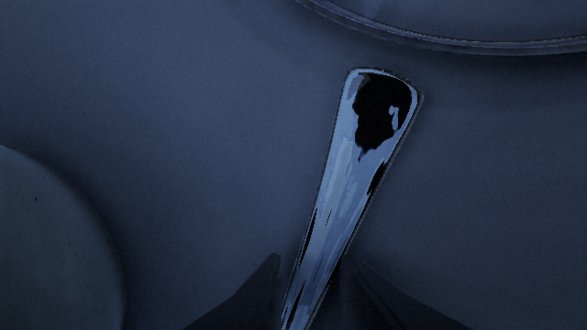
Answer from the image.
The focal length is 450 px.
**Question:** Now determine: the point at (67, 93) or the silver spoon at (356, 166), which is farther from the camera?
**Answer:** the point at (67, 93)

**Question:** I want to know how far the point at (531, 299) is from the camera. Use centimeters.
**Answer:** 10.4 cm

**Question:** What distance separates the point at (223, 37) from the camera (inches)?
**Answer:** 4.4 in

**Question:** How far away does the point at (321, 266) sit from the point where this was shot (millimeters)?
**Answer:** 114 mm

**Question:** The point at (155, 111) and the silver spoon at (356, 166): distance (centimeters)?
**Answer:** 5.8 cm

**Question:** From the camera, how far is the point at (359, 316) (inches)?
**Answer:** 3.3 in

